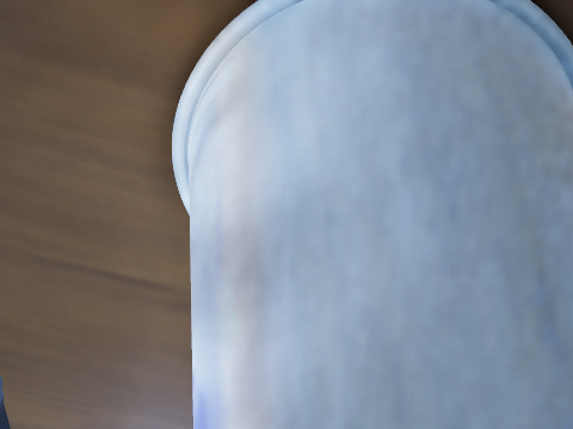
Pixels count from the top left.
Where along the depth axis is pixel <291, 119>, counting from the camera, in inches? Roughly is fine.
about 4 in
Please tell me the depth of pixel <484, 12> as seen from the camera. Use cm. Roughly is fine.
about 12 cm
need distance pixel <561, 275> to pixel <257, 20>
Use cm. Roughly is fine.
about 6 cm
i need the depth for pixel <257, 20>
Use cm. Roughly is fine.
about 13 cm
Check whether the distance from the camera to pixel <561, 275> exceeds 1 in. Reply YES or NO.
YES
